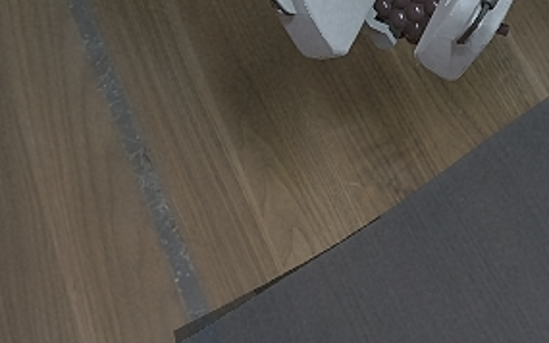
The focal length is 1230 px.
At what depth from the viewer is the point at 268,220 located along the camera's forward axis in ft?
3.538

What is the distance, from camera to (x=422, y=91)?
1130 millimetres

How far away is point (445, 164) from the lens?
1079 mm

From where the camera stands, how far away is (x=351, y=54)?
1170 millimetres

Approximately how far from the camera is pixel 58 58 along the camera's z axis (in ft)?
4.036

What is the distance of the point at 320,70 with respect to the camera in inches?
45.88

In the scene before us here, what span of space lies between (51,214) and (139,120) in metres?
0.122

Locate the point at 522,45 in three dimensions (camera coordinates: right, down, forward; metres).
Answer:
(0.232, -0.118, 1.141)

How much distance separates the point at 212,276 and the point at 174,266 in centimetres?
3.6

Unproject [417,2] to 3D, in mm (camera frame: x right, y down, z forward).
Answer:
(109, -129, 945)

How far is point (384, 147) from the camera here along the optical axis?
3.614 feet

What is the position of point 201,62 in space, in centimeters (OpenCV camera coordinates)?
(-6.9, -10.3, 119.6)

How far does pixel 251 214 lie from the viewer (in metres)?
1.085

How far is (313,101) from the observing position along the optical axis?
3.759 feet
